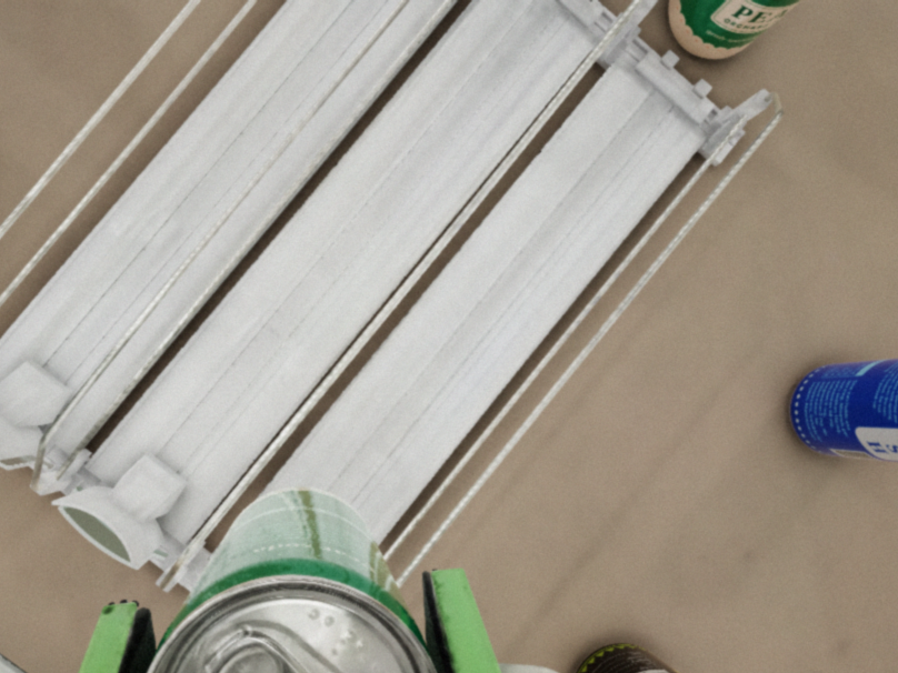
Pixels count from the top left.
<question>By how much should the gripper move forward to bring its tips level with the blue can @ (846, 413)? Answer in centimeters.</question>
<answer>18.2 cm</answer>
<question>Tool tip moves 30 cm along its heading. Still short of the white can rack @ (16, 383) afterwards? True or false?</question>
<answer>false</answer>
<question>Sideways distance, fingertips to the white can rack? Answer in centimeters.</question>
<answer>13.4 cm to the left</answer>
<question>Lateral offset, tool tip to the blue can @ (846, 413)? Answer in centimeters.</question>
<answer>27.5 cm to the right</answer>
